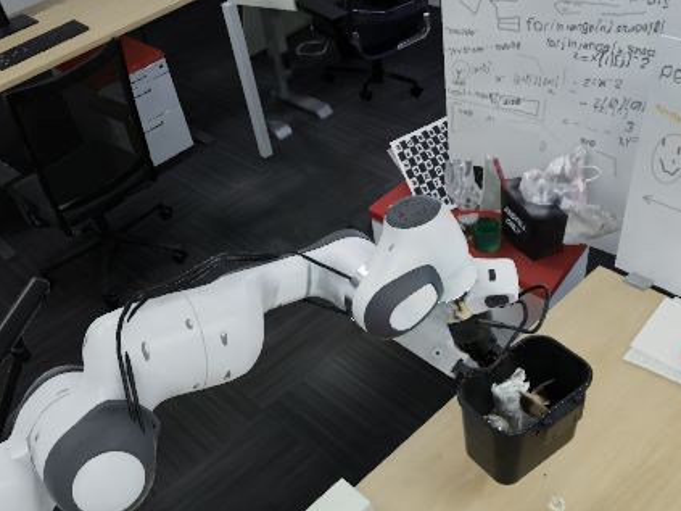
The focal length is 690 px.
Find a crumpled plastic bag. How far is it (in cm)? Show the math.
Position in the image: (564, 171)
Endpoints: (528, 201), (584, 174)
Span in the image = √((584 − 528)² + (201 − 174)²) = 62 px
Actual span ≈ 15.5 cm
Depth = focal length × actual span ÷ span in the image = 690 × 15.5 ÷ 62 = 172.5 cm
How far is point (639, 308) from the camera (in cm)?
150.5
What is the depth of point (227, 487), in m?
2.273
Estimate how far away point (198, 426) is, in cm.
246.7
